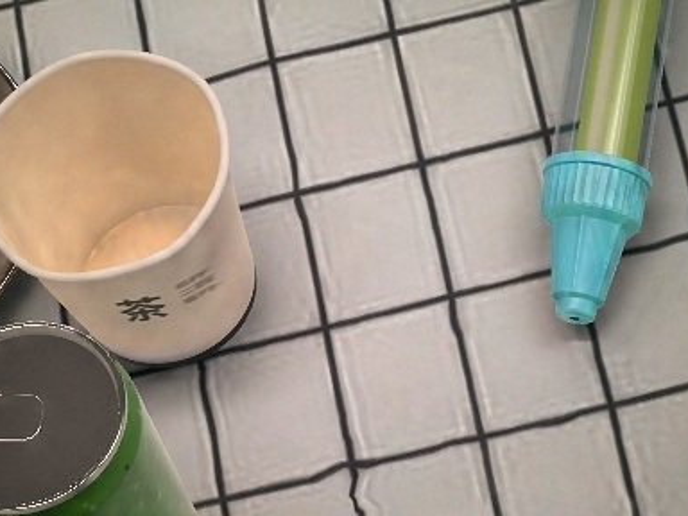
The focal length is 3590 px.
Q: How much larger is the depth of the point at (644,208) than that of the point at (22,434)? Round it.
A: Just about 15 cm.
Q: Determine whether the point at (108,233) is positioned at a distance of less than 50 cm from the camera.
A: nope
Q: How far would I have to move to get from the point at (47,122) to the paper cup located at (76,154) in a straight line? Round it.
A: 2 cm or so.
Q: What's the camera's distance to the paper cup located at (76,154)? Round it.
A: Somewhere near 104 cm.
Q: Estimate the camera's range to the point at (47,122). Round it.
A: The depth is 102 cm.
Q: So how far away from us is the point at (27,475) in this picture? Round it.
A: I'd estimate 88 cm.
